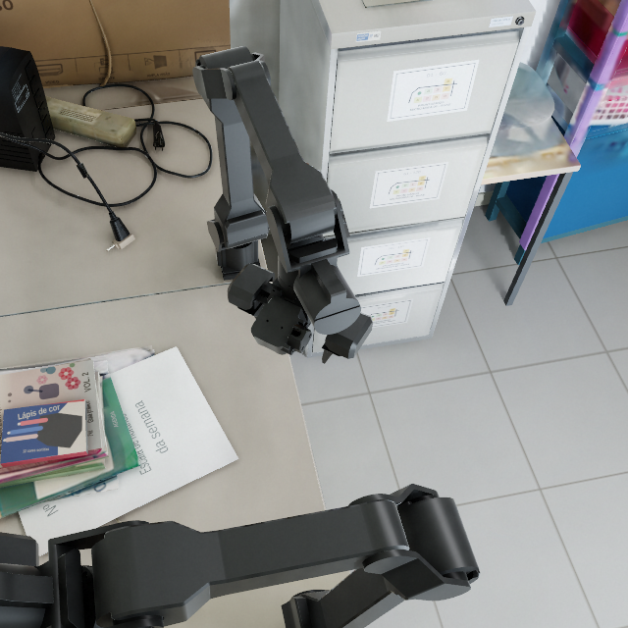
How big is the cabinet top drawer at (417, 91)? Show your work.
Actual span ≈ 43.2 cm
Opposite edges: (333, 101), (506, 81)
Apparent span = √((506 - 333)² + (101 - 81)²) = 174 px
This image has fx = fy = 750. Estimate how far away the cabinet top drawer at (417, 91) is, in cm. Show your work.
Depth = focal length × actual span / apparent span = 750 × 43.2 / 174 = 186.2 cm
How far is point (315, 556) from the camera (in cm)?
54.5
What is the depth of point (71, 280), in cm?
125.5
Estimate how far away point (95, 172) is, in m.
1.40
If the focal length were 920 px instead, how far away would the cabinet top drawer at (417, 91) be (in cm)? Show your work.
Depth = focal length × actual span / apparent span = 920 × 43.2 / 174 = 228.4 cm
